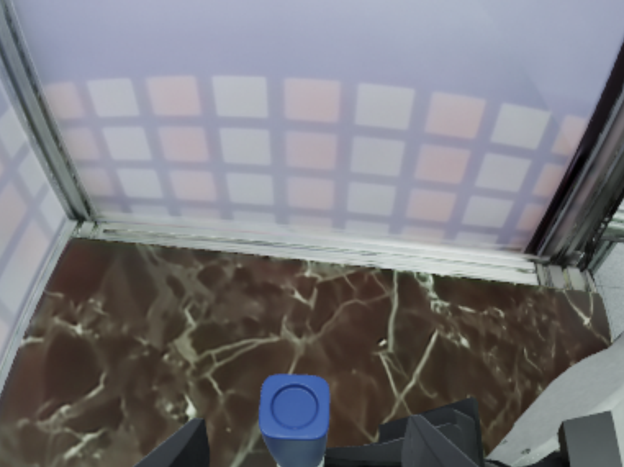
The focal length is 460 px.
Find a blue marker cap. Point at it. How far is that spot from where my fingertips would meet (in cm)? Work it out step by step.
Where the fingertips would meet: pixel (305, 436), depth ~ 11.0 cm
Blue marker cap: pixel (297, 418), depth ~ 10.0 cm
Forward = object depth - fingertip depth = 10.0 - 11.0 = -1.0 cm
Right of the fingertips ~ -0.2 cm
Down from the fingertips ~ -0.8 cm
Straight-line distance = sqrt(forward**2 + right**2 + down**2) = sqrt((-1.0)**2 + (-0.2)**2 + (-0.8)**2) = 1.3 cm
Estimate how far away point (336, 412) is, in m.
0.432
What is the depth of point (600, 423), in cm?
17.2
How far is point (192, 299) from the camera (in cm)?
50.6
